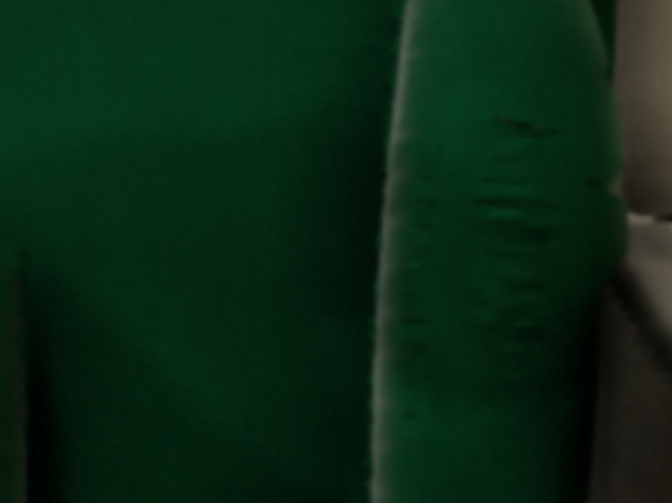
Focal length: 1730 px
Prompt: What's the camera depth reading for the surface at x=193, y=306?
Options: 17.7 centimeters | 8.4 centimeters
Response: 8.4 centimeters

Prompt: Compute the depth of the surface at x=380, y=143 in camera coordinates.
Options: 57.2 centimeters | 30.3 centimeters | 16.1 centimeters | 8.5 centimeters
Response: 8.5 centimeters

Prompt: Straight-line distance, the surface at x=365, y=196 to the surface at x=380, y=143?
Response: 0.3 centimeters

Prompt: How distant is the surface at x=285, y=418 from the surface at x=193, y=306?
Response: 0.7 centimeters

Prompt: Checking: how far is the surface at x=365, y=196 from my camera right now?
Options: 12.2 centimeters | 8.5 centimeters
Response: 8.5 centimeters

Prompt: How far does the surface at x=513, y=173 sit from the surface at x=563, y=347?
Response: 0.7 centimeters

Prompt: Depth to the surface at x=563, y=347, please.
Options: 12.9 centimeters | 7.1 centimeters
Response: 7.1 centimeters

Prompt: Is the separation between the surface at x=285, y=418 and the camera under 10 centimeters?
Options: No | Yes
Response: Yes

